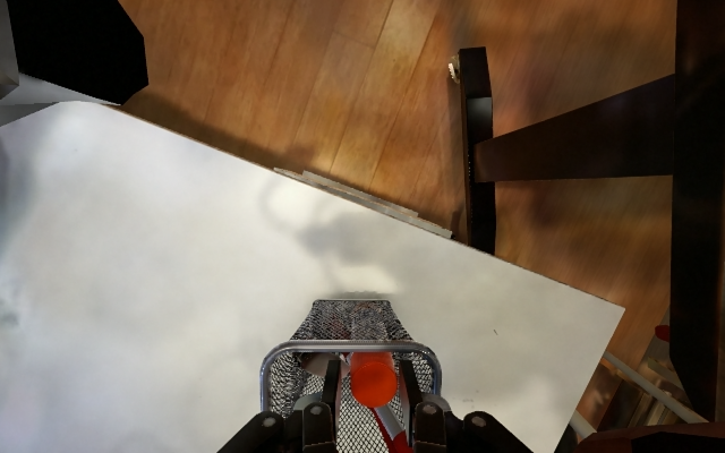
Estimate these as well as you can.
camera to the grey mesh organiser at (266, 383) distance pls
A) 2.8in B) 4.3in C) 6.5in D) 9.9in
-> C)
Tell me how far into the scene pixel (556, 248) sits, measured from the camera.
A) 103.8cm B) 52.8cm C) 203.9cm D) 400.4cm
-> A)
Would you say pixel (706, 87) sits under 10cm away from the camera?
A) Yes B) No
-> B)
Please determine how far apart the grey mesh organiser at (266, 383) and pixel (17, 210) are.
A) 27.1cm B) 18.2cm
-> A)
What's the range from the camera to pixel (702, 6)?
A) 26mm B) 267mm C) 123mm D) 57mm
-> B)
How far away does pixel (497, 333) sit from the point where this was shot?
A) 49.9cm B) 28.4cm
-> B)
